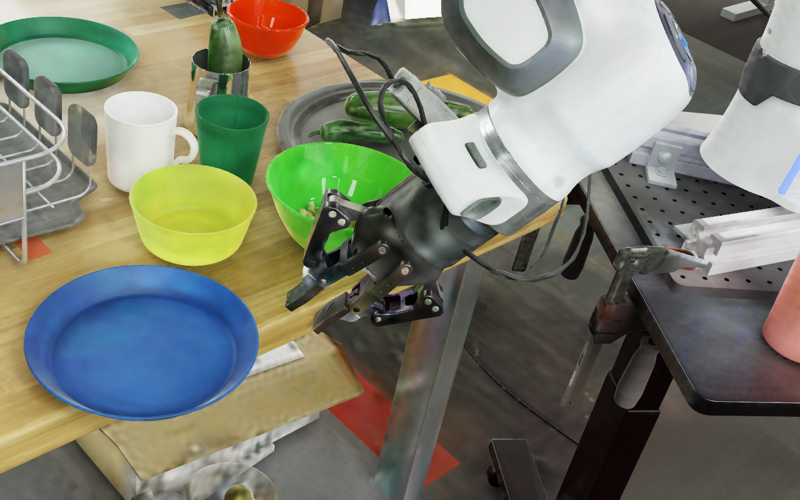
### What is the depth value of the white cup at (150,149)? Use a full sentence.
Looking through the camera, the white cup at (150,149) is about 37.4 inches away.

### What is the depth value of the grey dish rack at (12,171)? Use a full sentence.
Looking through the camera, the grey dish rack at (12,171) is about 30.9 inches away.

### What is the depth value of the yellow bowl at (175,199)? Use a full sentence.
Looking through the camera, the yellow bowl at (175,199) is about 37.7 inches away.

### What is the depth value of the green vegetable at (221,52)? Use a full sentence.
Looking through the camera, the green vegetable at (221,52) is about 41.9 inches away.

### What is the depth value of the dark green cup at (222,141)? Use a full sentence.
Looking through the camera, the dark green cup at (222,141) is about 38.0 inches away.

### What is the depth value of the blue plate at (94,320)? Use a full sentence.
Looking through the camera, the blue plate at (94,320) is about 32.0 inches away.

